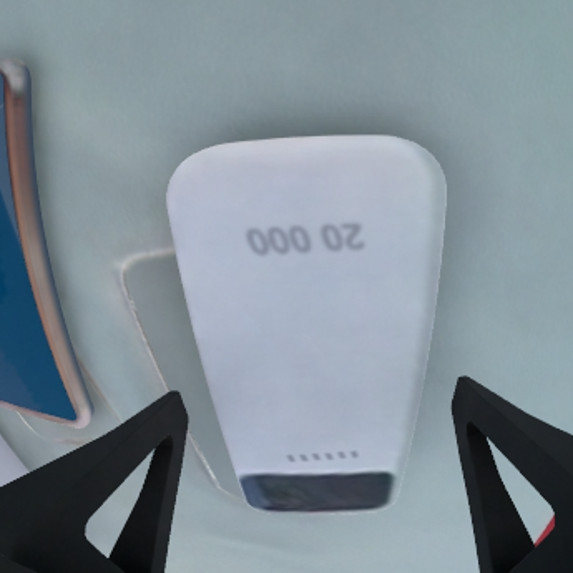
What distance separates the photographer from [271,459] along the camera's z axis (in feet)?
0.41

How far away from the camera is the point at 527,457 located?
60 mm

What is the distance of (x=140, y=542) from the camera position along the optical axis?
83 mm

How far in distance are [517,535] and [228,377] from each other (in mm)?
98

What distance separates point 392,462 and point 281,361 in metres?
0.06

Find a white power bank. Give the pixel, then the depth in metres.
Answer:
(334, 382), 0.106 metres

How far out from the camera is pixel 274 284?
93 millimetres

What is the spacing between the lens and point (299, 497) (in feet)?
0.45

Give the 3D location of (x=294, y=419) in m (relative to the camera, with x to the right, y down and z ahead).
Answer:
(0.002, 0.043, 0.115)

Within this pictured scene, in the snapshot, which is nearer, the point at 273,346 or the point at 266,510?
the point at 273,346

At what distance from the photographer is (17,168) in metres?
0.10

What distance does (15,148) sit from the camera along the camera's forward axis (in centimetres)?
9.8

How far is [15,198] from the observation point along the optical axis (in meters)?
0.11

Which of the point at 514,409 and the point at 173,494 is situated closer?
the point at 514,409

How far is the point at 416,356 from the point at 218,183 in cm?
7.1

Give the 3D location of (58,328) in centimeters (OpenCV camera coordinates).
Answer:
(-9.7, 1.6, 13.5)

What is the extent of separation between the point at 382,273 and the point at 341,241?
13mm

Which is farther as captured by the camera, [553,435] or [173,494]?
[173,494]
